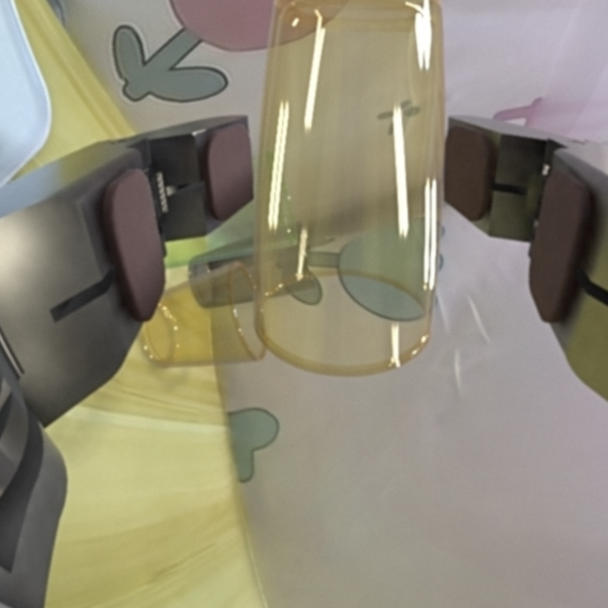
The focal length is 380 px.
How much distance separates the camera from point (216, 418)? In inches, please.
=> ~15.6 inches
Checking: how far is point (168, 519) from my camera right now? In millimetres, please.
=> ~248 millimetres
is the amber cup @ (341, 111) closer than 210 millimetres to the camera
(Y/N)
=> Y
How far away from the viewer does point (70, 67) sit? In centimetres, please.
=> ~22.2 centimetres
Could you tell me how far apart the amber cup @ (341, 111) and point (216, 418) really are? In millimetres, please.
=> ~364 millimetres
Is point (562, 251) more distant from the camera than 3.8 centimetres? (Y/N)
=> Y
